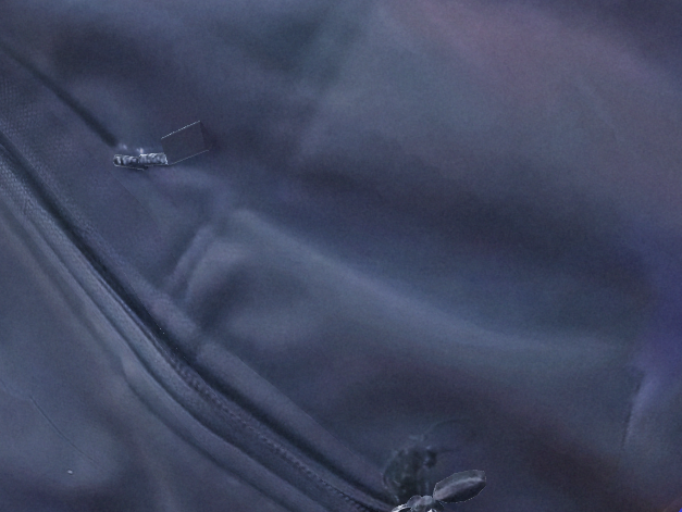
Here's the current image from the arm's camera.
How far apart are the spot at (147,511) and the spot at (348,172) in real space, point to point, in cm?
11.1
Camera-to-spot at (149,101) range, in cm?
10.5
What's the length of the vector from the spot at (211,183) to the spot at (120,382), in cm?
5.2
From the camera, how far is the spot at (147,511), in cm?
13.0
Please report the distance between the lens and the spot at (211,183). [cm]
11.1
Compute the norm of the vector from the spot at (66,228) to the spot at (518,445). [cm]
12.4
Camera distance of the spot at (66,228), in cm?
11.9
How much distance separates the camera from the spot at (348,172), in cm?
9.7
